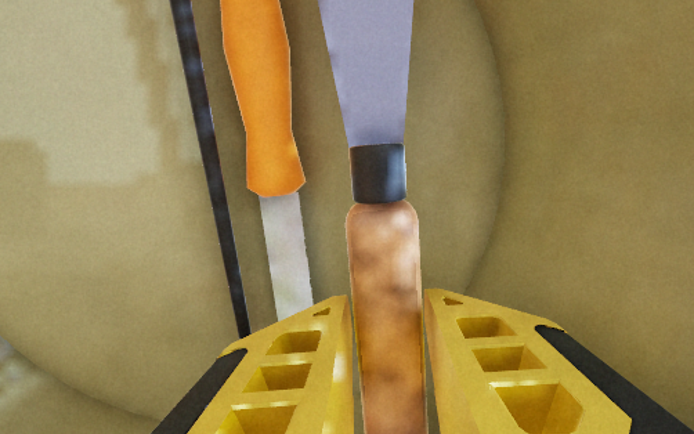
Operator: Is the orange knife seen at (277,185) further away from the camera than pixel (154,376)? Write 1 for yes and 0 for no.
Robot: 0
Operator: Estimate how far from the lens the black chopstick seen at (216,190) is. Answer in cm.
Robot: 11.1
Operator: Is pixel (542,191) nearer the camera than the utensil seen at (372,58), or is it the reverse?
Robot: utensil seen at (372,58)
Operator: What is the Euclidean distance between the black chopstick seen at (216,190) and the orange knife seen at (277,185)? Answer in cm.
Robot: 2.1
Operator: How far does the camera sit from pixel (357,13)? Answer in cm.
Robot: 7.4
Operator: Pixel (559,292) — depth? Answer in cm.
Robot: 9.2
